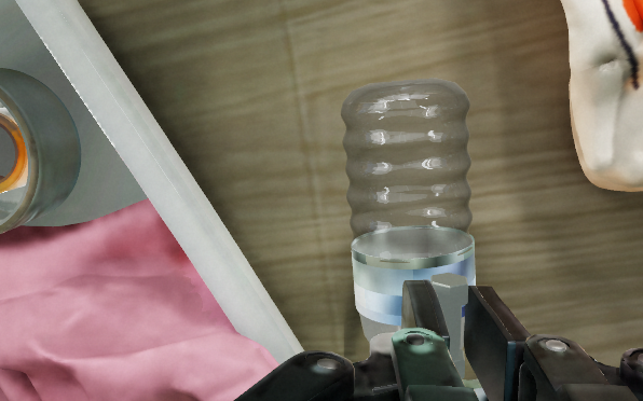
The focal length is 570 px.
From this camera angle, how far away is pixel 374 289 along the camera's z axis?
0.892 ft

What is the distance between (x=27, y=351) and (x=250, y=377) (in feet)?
0.29

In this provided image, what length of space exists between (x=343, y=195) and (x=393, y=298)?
0.07 meters

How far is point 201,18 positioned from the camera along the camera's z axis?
0.30m

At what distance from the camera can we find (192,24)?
1.001 feet

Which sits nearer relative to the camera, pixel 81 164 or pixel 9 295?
pixel 9 295

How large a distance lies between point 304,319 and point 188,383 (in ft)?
0.44

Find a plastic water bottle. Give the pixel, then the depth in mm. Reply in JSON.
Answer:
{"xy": [420, 153], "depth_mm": 252}

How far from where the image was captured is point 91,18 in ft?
1.01

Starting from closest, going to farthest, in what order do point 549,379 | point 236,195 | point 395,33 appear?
point 549,379
point 395,33
point 236,195

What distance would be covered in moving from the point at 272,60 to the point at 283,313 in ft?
0.48

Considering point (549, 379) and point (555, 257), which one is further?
point (555, 257)

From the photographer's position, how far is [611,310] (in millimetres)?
325

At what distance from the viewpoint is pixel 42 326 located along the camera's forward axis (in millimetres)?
236

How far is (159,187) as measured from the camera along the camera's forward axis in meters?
0.22

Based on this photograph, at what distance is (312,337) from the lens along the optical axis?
337mm

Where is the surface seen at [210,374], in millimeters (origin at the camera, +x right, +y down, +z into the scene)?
(-41, 64, 209)

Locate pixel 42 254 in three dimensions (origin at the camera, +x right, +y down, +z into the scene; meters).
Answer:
(-0.136, 0.027, 0.277)
